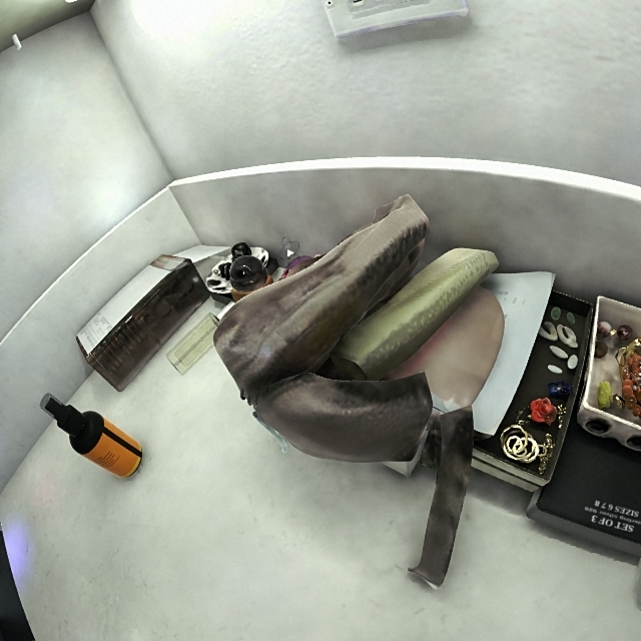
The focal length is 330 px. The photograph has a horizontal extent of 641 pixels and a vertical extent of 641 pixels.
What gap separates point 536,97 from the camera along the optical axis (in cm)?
15.9

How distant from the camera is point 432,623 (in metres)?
0.146

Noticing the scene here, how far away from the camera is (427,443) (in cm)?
22.1

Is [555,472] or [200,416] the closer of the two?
[555,472]

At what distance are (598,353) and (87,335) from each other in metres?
0.593

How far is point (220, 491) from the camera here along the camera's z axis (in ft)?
0.868

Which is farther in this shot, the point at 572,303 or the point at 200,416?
the point at 200,416

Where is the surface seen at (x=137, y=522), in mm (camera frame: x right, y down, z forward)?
(-185, 204, 257)

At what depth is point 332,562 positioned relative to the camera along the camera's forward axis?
0.199 meters

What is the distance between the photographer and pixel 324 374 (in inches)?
9.16

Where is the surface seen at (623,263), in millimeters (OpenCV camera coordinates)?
(231, -43, 176)

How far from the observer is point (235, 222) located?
463 mm

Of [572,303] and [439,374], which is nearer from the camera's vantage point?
[439,374]

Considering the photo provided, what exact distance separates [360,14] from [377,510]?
0.375 metres

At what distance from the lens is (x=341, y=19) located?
184mm

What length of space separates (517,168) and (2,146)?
614 millimetres

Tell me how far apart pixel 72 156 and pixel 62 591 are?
22.98 inches

